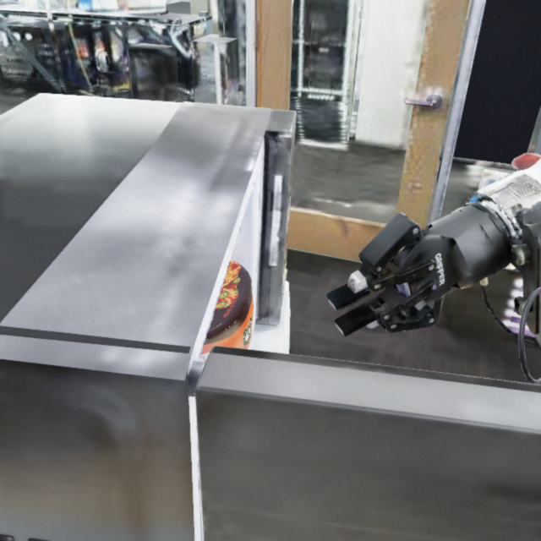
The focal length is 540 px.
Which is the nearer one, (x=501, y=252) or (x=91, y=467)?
(x=91, y=467)

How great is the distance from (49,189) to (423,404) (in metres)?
0.31

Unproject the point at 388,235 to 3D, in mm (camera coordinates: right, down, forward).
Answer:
(111, -33, 505)

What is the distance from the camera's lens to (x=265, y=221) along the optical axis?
0.60 meters

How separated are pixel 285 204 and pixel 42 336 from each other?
36.2cm

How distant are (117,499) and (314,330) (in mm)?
2153

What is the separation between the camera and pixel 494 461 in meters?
0.24

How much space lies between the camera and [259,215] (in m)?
0.59

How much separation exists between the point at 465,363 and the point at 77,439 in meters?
2.21

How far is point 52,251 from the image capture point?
326 millimetres

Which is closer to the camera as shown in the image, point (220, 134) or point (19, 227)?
point (19, 227)

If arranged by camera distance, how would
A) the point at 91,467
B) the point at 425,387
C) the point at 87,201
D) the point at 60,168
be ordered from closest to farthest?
the point at 425,387
the point at 91,467
the point at 87,201
the point at 60,168

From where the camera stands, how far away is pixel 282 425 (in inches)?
9.55

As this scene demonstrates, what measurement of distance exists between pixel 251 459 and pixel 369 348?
7.028 feet

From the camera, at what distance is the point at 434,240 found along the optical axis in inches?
20.29

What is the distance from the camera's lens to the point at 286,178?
567 millimetres

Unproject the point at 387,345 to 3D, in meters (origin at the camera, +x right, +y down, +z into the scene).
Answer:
(0.513, 0.328, 2.361)

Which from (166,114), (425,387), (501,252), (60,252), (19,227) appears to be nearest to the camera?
(425,387)

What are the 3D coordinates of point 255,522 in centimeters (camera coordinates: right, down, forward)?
(-0.8, 13.4, 28.5)

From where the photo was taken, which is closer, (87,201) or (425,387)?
(425,387)

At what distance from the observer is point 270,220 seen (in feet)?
1.95

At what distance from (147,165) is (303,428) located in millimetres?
285

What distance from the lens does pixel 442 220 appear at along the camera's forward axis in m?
0.54
